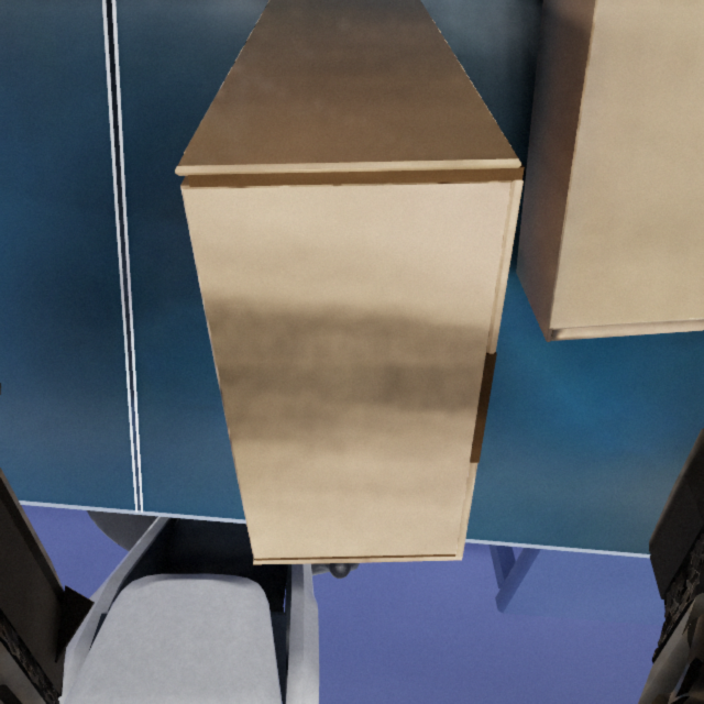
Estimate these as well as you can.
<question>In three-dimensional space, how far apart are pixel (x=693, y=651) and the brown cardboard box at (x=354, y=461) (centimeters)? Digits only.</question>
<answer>7.9</answer>
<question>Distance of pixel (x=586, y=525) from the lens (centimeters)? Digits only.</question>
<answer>46.1</answer>
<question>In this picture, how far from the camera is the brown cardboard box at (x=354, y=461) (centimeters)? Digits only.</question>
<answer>14.2</answer>
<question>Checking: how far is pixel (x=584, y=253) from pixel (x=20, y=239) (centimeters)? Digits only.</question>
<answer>26.8</answer>
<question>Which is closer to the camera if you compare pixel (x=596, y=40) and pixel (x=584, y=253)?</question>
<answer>pixel (x=596, y=40)</answer>
